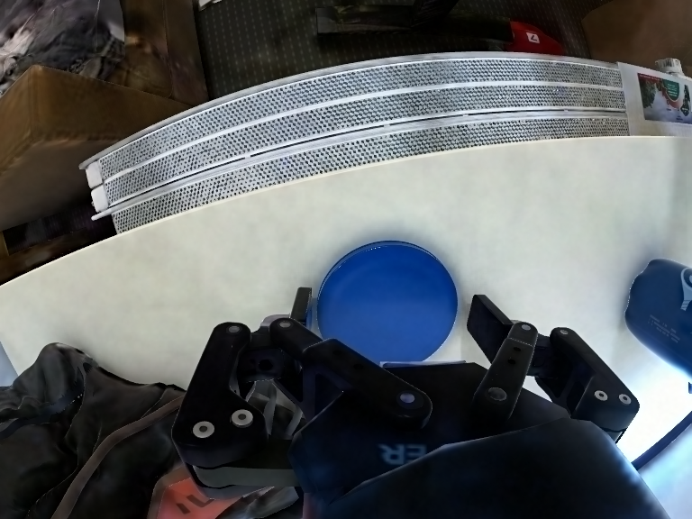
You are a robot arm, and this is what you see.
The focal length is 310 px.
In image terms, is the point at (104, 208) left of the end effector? Yes.
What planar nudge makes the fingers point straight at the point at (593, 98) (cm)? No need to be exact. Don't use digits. Thirty-one centimetres to the right, nineteen centimetres up.
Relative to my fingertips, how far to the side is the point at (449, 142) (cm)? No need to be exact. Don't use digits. Nine centimetres to the right.
